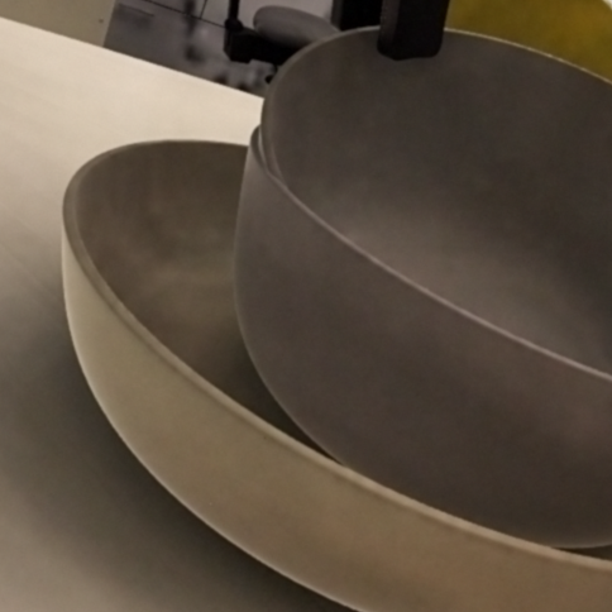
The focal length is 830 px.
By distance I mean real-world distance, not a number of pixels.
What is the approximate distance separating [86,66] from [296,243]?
383 millimetres

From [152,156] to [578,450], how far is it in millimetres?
169

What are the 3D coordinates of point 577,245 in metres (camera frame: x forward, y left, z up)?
(0.310, -0.104, 0.023)

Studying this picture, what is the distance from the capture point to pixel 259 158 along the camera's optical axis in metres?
0.21

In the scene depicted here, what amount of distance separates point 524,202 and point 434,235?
0.04 meters

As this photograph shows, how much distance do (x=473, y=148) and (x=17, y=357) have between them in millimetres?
179

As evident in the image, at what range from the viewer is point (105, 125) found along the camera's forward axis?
0.43 metres

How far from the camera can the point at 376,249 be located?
11.56 inches

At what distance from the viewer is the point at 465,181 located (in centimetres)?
31.6

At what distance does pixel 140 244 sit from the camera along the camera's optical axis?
27.9 centimetres

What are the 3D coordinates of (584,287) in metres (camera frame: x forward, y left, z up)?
(0.303, -0.104, 0.007)

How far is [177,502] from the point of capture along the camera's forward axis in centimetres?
20.1

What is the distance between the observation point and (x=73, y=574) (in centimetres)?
17.2

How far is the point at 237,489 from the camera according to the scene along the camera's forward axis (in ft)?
0.53

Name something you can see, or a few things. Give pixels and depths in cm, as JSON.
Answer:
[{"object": "grey bowl", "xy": [574, 440], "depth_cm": 17.2}]
